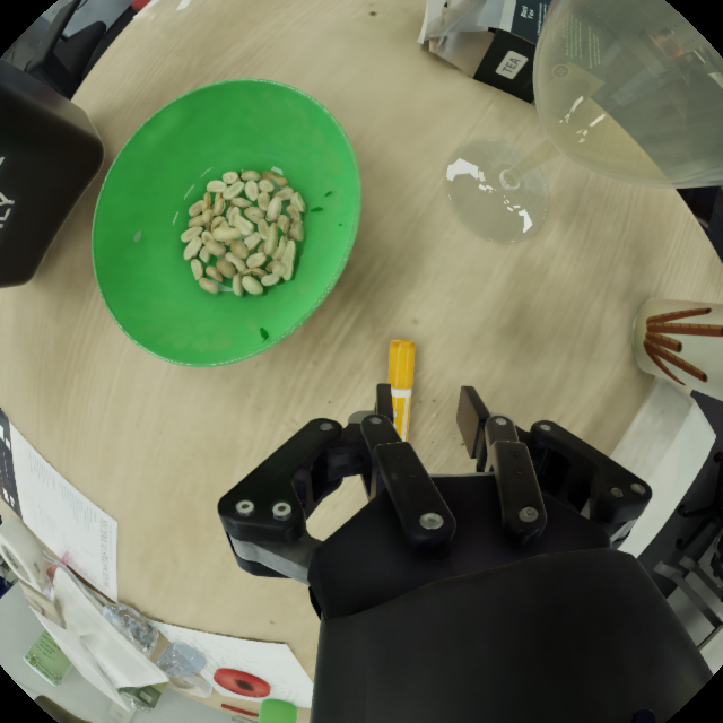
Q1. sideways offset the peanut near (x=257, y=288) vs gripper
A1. 0.098 m left

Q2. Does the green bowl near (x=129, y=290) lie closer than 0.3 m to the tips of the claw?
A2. Yes

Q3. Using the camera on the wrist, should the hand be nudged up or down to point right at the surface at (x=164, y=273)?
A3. Up

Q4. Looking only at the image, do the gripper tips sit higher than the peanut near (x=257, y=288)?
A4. No

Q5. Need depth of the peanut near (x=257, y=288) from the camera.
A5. Approximately 0.192 m

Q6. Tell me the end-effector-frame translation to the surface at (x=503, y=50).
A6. 0.060 m right; 0.224 m up; 0.036 m forward

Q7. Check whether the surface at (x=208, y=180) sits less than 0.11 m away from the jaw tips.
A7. No

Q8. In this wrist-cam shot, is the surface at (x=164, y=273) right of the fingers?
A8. No

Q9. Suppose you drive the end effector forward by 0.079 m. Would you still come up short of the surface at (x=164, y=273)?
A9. No

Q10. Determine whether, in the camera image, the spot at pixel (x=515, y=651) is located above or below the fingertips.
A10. Below

